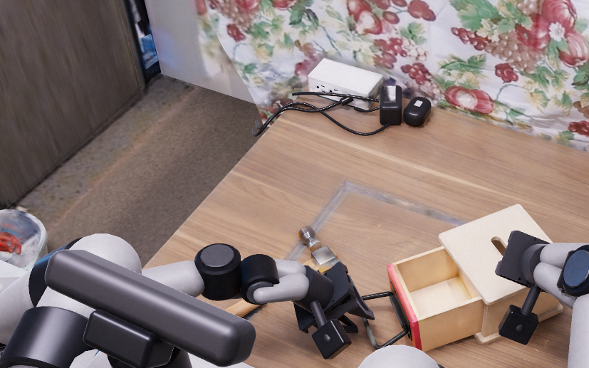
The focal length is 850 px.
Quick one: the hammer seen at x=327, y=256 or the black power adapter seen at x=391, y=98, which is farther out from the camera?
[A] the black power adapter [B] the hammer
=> [A] the black power adapter
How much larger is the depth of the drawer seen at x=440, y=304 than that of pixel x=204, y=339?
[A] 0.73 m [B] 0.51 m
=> [A] 0.73 m
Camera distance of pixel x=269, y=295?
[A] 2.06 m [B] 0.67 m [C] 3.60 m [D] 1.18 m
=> [D] 1.18 m
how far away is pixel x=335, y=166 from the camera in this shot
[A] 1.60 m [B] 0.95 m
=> [A] 1.60 m
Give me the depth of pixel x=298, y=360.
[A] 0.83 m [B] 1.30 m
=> [B] 1.30 m
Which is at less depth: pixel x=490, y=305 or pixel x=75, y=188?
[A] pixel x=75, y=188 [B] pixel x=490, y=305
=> [B] pixel x=490, y=305
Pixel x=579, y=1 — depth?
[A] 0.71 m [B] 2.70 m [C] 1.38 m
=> [C] 1.38 m
